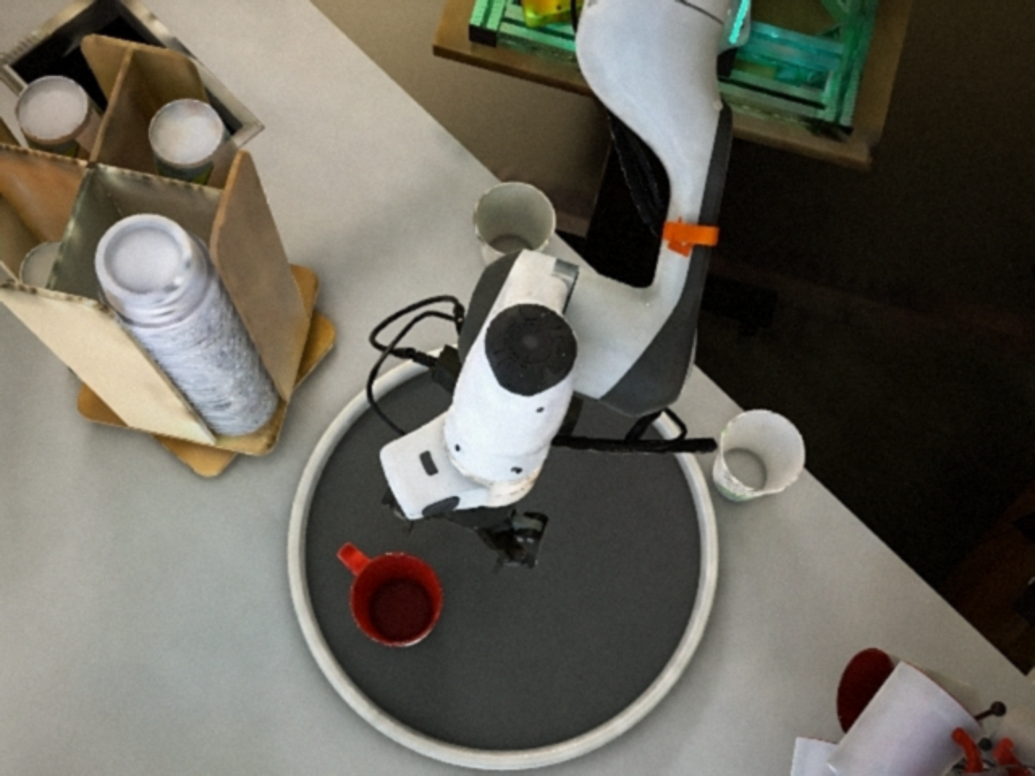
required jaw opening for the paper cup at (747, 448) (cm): 9.2
